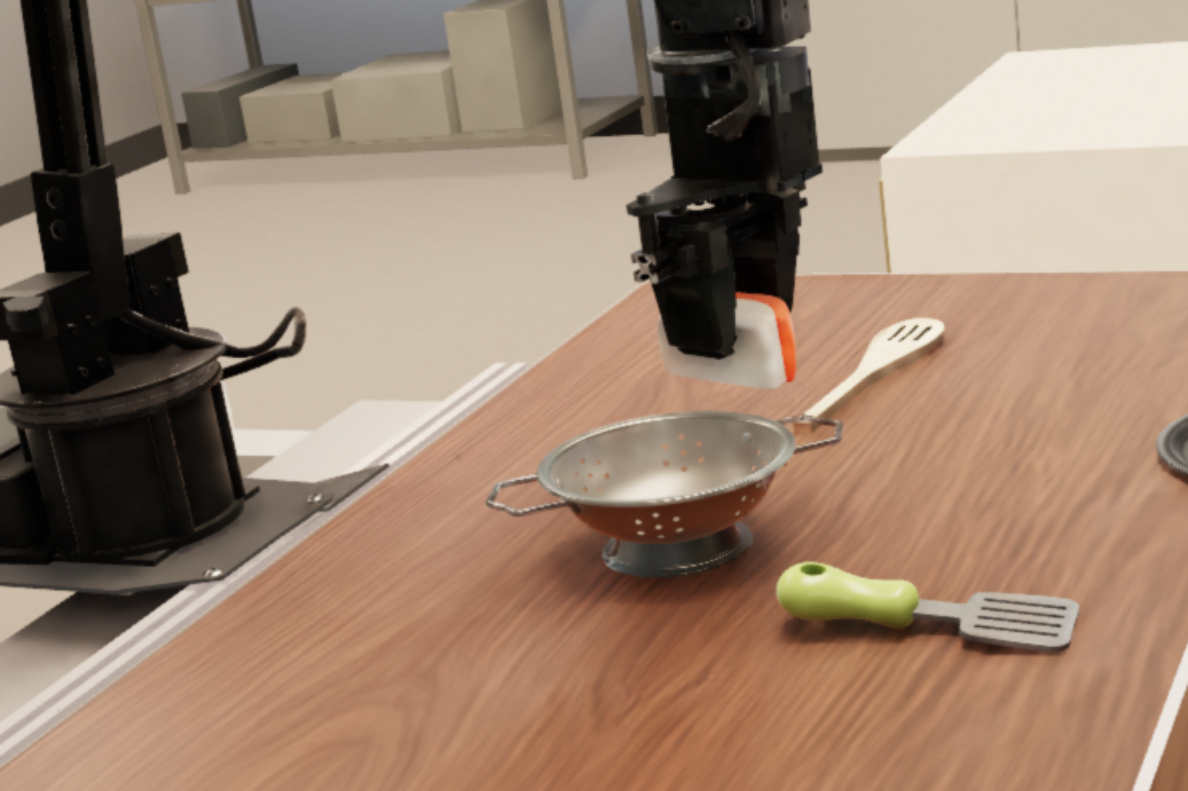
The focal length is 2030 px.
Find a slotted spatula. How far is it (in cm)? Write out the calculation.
Location: (898, 612)
Edge pixels: (777, 586), (1073, 629)
Size in pixels = √((1073 - 777)² + (629 - 586)²) = 299 px
Real size ≈ 9.8 cm
Depth = focal length · real size / size in pixels = 2030 · 9.8 / 299 = 66.5 cm
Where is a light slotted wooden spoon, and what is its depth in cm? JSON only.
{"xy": [883, 355], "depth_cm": 94.5}
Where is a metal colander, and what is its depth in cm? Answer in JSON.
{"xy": [705, 517], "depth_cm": 73.4}
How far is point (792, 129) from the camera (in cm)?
70.7
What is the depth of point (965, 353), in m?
0.948
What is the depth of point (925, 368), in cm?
93.7
